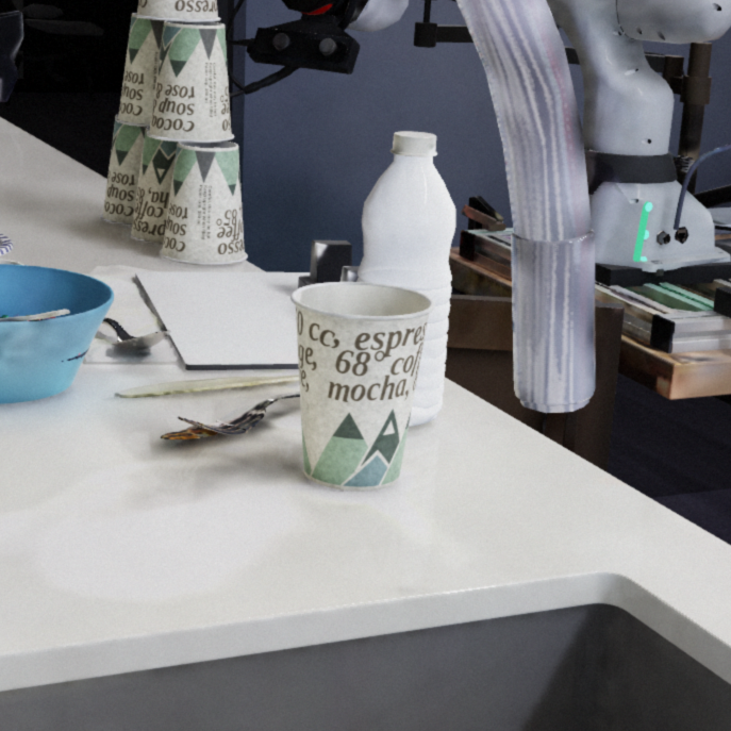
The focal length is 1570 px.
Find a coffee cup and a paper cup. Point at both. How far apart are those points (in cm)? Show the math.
Coffee cup: at (202, 86), depth ≈ 155.8 cm
Paper cup: at (385, 333), depth ≈ 93.3 cm
Offset across the image ≈ 28.0 cm
Depth offset = 155.8 − 93.3 = 62.5 cm
Distance = √(offset across the image² + depth offset²) = √(28.0² + 62.5²) = 68.5 cm
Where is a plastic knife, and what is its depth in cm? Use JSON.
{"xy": [133, 394], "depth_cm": 112.5}
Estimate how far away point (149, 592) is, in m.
0.811
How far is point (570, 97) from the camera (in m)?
0.440
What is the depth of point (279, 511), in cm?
92.9
